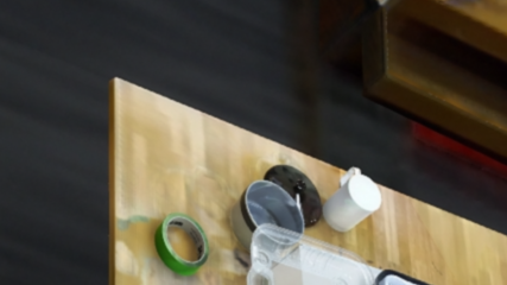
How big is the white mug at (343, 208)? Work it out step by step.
Actual size ≈ 10.7 cm
Edge pixels: (328, 224), (372, 180)
Size in the image = sqrt((372 - 328)^2 + (224 - 180)^2) = 62 px
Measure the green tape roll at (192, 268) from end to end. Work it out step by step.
Actual size ≈ 9.7 cm
Edge pixels: (161, 223), (202, 265)
Size in the image = sqrt((202 - 161)^2 + (265 - 223)^2) = 59 px
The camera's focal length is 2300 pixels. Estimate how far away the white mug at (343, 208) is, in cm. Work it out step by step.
Depth = focal length * actual size / size in the image = 2300 * 10.7 / 62 = 396.9 cm
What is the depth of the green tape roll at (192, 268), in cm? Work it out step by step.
Depth = focal length * actual size / size in the image = 2300 * 9.7 / 59 = 378.1 cm
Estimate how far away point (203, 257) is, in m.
3.743
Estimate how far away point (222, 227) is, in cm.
384.3
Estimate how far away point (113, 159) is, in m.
3.776
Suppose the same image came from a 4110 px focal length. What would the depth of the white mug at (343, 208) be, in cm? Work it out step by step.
Depth = focal length * actual size / size in the image = 4110 * 10.7 / 62 = 709.3 cm
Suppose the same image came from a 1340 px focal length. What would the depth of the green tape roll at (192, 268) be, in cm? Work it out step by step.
Depth = focal length * actual size / size in the image = 1340 * 9.7 / 59 = 220.3 cm
